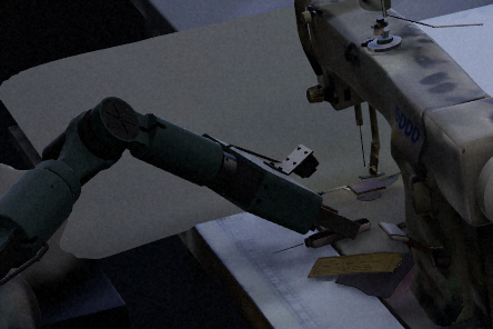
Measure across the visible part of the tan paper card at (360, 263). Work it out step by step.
Real size ≈ 9.3 cm
Edges: (312, 267), (402, 261)
Apparent size = √((402 - 312)² + (267 - 261)²) = 90 px
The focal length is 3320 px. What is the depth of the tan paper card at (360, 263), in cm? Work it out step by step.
Distance = focal length · real size / apparent size = 3320 · 9.3 / 90 = 343.1 cm
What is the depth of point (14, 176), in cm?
451.9
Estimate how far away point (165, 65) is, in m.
3.961
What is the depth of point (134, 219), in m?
3.547
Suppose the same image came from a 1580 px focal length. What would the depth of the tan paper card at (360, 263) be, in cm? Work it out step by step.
Distance = focal length · real size / apparent size = 1580 · 9.3 / 90 = 163.3 cm
